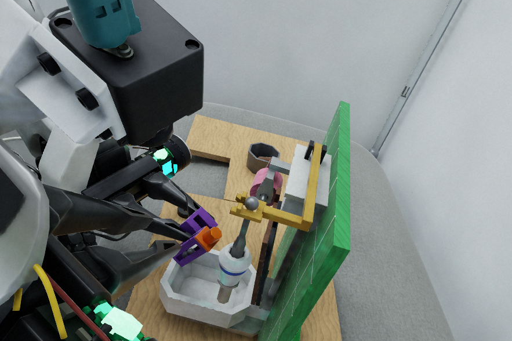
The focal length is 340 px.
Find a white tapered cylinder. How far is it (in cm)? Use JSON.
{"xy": [227, 270], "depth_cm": 21.7}
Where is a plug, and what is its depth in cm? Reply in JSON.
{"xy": [204, 239], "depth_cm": 26.7}
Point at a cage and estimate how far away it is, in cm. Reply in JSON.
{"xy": [196, 225], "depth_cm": 28.8}
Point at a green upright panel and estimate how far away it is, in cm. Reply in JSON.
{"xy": [278, 315], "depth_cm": 28.3}
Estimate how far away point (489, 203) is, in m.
0.662
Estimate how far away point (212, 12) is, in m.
0.840
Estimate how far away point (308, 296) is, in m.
0.211
